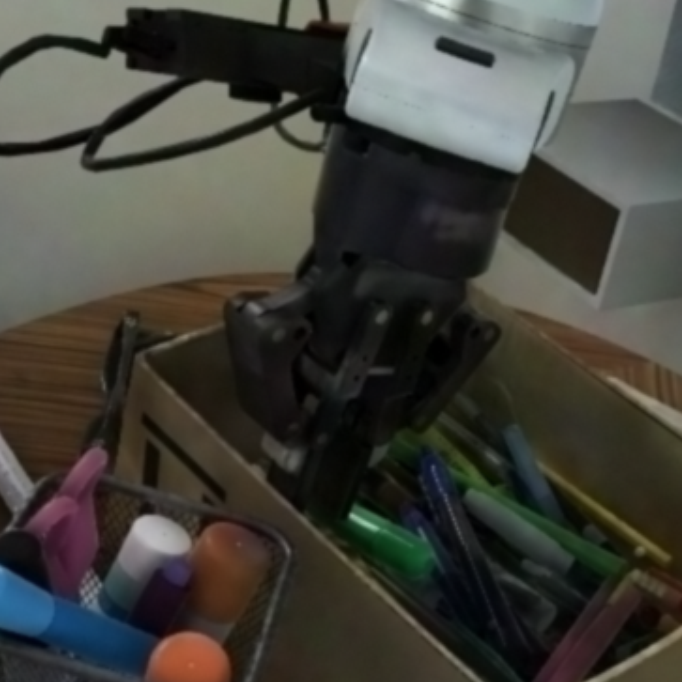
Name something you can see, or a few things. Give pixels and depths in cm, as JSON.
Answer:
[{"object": "blue pen", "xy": [444, 493], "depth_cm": 67.1}, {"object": "pink scissors", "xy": [77, 545], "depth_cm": 52.1}]

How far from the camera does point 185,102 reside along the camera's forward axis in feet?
7.52

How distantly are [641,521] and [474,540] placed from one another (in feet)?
0.30

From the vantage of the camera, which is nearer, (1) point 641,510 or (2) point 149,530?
(2) point 149,530

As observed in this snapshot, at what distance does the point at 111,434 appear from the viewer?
0.72 metres

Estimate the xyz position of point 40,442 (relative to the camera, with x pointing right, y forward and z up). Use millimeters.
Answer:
(-148, 735, -50)

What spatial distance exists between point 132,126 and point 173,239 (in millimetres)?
226

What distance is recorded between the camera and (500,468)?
0.71 m

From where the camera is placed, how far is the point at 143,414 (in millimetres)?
623

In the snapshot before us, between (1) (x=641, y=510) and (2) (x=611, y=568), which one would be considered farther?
(1) (x=641, y=510)

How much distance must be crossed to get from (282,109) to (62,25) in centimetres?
164.7

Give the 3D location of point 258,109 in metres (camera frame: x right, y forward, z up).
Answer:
(-0.132, 2.379, 0.367)

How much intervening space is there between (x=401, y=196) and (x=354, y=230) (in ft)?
0.07

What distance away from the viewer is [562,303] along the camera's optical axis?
251.3 cm

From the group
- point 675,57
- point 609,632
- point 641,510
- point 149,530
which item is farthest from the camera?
point 675,57

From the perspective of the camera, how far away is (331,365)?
0.60 metres

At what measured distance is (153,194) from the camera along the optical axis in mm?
2343

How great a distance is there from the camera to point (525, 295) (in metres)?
2.59
